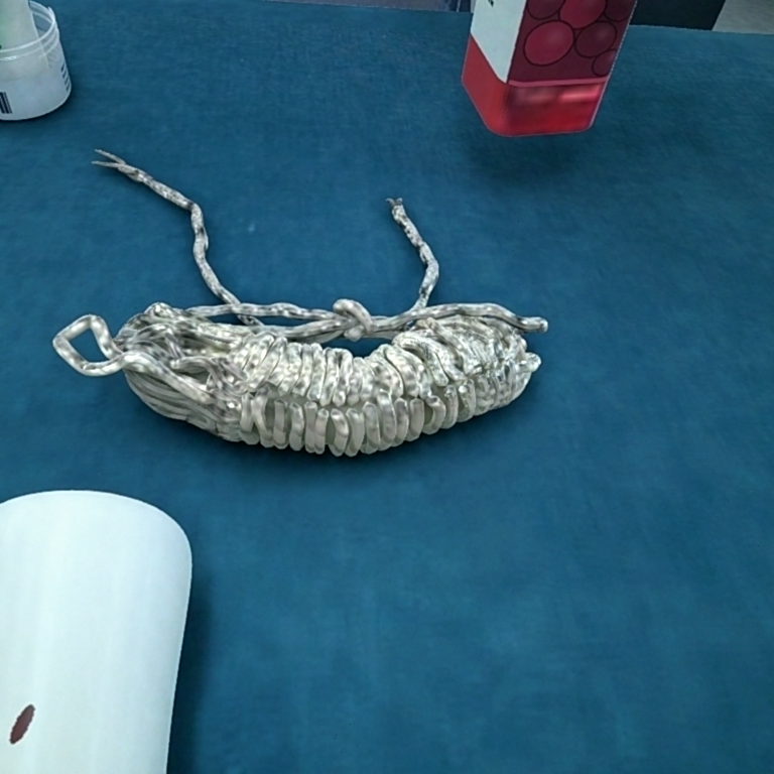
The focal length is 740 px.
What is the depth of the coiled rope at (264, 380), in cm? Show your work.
Physical size ≈ 16.0 cm
Endpoints: (82, 373), (523, 390)
Size in pixels = √((523 − 82)² + (390 − 373)²) = 441 px
Distance from the camera = focal length × physical size ÷ size in pixels = 740 × 16.0 ÷ 441 = 26.8 cm
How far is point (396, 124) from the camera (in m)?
0.423
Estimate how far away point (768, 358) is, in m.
0.342
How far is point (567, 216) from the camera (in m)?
0.390
